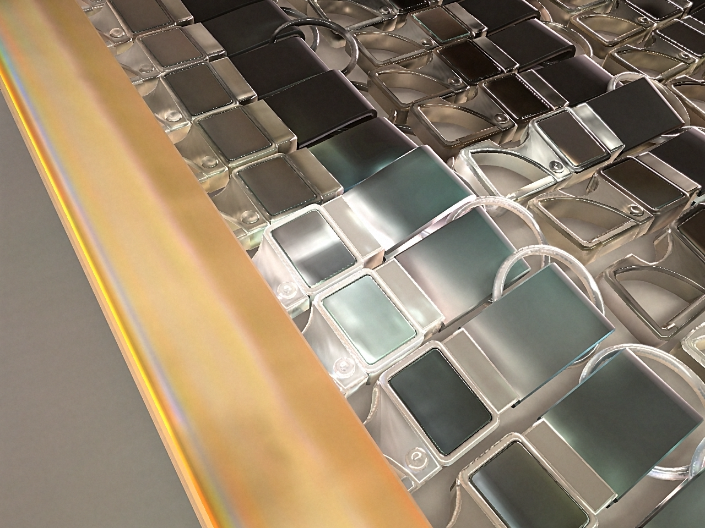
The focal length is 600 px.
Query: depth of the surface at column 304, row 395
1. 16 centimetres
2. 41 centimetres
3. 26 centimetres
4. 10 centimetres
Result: 4. 10 centimetres
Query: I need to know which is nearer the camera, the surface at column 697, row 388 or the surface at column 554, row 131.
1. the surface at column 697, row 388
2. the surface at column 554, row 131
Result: 1. the surface at column 697, row 388
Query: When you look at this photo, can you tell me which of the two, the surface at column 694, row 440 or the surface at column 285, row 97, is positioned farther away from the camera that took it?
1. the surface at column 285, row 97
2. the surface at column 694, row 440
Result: 1. the surface at column 285, row 97
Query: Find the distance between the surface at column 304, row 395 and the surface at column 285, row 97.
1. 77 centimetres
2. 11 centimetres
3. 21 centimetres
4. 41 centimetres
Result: 2. 11 centimetres
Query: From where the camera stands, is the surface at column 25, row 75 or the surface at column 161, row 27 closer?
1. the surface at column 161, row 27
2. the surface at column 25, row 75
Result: 2. the surface at column 25, row 75
